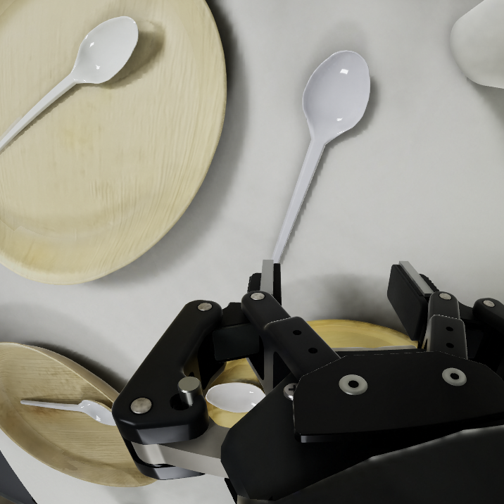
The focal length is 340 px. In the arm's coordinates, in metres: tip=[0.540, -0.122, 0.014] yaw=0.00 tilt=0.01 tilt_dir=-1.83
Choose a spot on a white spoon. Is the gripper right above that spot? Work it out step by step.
White spoon: pixel (343, 107)
Where the gripper would land: (320, 232)
Gap right in the image ≈ 0.010 m
Gap up in the image ≈ 0.084 m
Image right, in the arm's axes = (cos(yaw), sin(yaw)) = (cos(0.00), sin(0.00)) = (1.000, 0.000)
Image up, in the arm's axes = (-sin(yaw), cos(yaw)) = (0.000, 1.000)
Move = gap right × image right + gap up × image up = 0.010 × (1.000, 0.000) + 0.084 × (0.000, 1.000) = (0.010, 0.084) m
Target = tip + move = (0.540, -0.122) + (0.010, 0.084) = (0.550, -0.038) m
Length of the move = √(0.010² + 0.084²) = 0.085 m
Lined up (within 0.02 m)? 0.085 ≥ 0.02, so no
